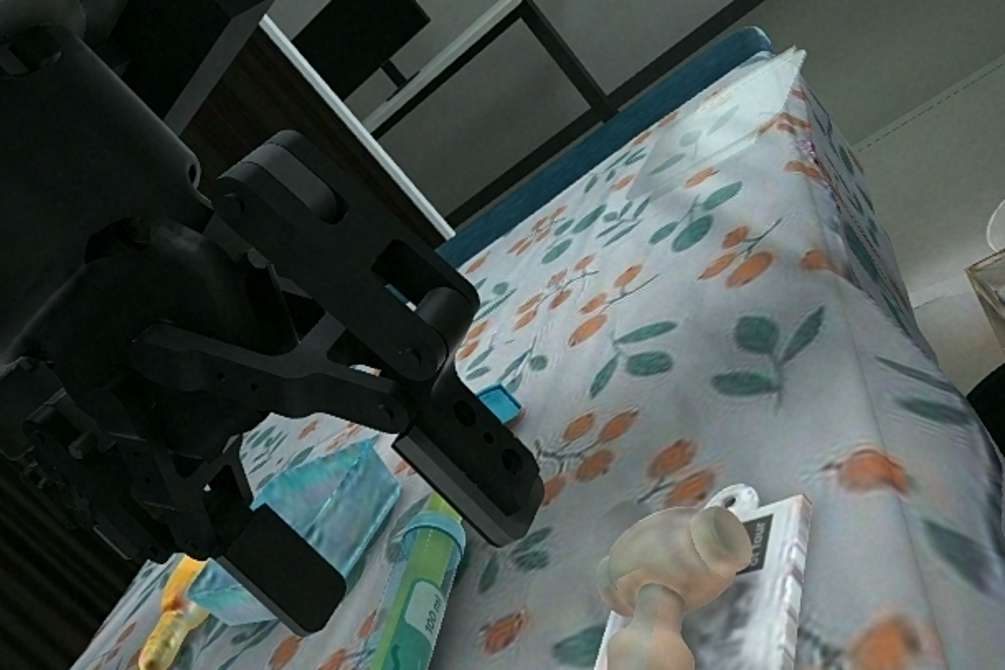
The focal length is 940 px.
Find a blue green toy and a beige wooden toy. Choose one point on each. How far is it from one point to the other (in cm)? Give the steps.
Blue green toy: pixel (424, 542), depth ≈ 45.8 cm
Beige wooden toy: pixel (700, 550), depth ≈ 29.7 cm
Offset across the image ≈ 9.1 cm
Depth offset = 45.8 − 29.7 = 16.1 cm
Straight-line distance = √(offset across the image² + depth offset²) = √(9.1² + 16.1²) = 18.5 cm
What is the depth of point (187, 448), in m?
0.249
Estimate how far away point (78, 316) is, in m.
0.234
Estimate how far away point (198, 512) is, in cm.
26.6
